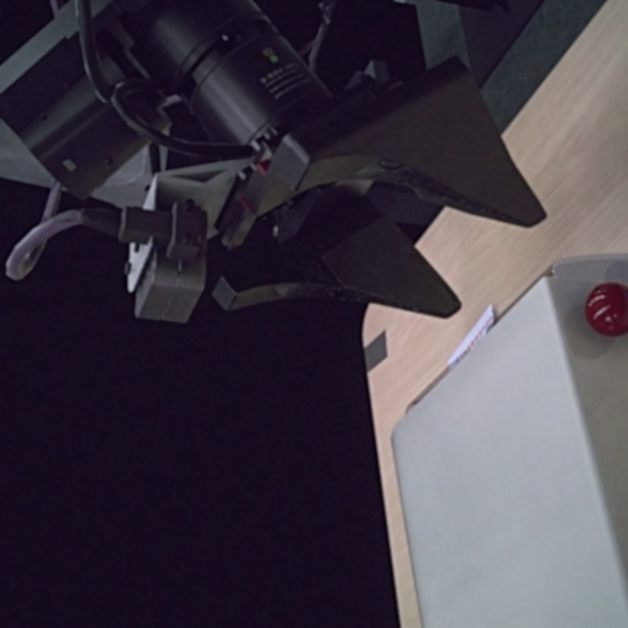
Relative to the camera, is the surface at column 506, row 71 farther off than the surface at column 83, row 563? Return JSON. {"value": true}
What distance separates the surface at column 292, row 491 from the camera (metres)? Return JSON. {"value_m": 1.75}
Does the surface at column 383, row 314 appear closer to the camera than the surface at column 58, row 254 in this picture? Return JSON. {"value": true}
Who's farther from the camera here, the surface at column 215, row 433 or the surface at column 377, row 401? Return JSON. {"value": "surface at column 215, row 433"}
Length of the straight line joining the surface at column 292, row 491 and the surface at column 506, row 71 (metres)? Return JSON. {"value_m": 0.90}
